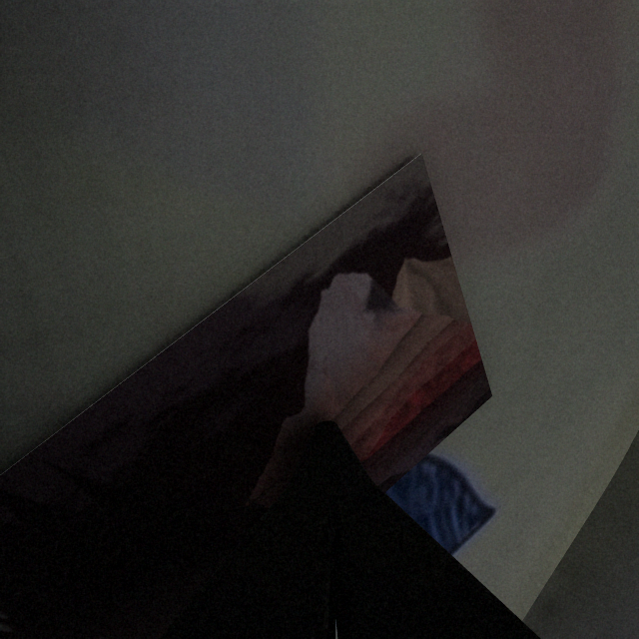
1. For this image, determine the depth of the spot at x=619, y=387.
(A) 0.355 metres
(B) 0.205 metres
(B)
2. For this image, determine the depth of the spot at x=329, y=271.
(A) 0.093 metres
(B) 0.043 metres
(A)
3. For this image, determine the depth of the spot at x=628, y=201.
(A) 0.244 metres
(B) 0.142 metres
(B)
